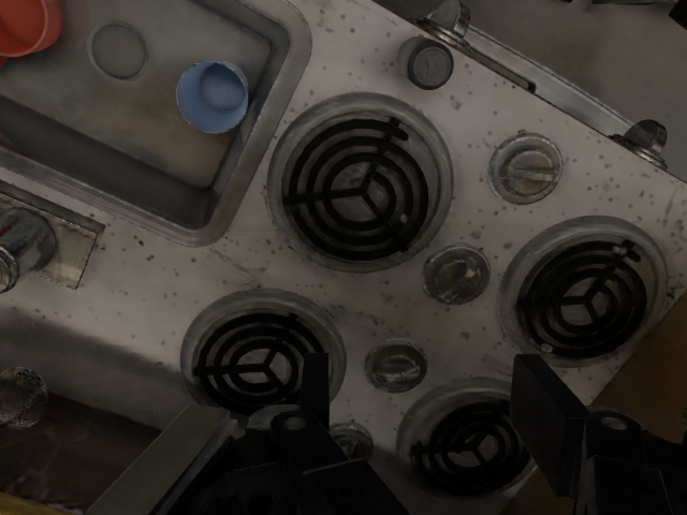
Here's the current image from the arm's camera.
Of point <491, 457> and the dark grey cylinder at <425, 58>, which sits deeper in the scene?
point <491, 457>

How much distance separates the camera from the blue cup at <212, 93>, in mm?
453

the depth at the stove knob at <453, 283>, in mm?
443

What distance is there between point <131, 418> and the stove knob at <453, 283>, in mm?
297

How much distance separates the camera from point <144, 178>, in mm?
455

